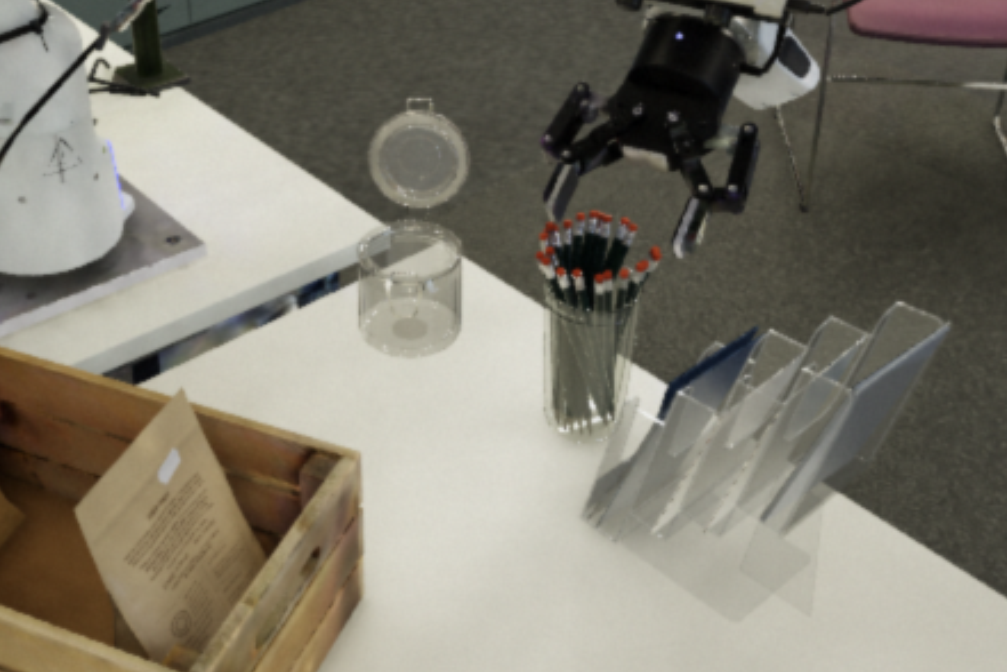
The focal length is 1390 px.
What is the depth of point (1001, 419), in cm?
229.3
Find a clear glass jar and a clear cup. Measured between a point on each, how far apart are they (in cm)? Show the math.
Clear glass jar: at (405, 300), depth ≈ 122.7 cm
Clear cup: at (587, 398), depth ≈ 112.8 cm
Gap across the image ≈ 16.4 cm
Depth gap = 122.7 − 112.8 = 9.9 cm
Total distance = √(gap across the image² + depth gap²) = √(16.4² + 9.9²) = 19.2 cm
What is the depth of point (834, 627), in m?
0.99
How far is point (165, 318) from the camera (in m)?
1.29
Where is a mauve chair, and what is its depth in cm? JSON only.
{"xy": [944, 3], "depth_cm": 262.4}
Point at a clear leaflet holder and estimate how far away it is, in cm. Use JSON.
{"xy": [807, 451], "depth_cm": 87.1}
